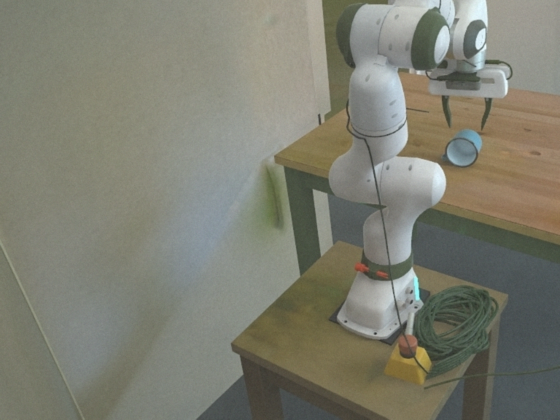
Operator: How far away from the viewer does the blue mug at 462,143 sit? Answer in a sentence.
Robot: The depth of the blue mug at 462,143 is 1.77 m.
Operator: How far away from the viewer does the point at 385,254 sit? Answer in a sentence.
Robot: The depth of the point at 385,254 is 1.42 m.
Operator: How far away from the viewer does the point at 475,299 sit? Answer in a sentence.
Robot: The depth of the point at 475,299 is 1.47 m.
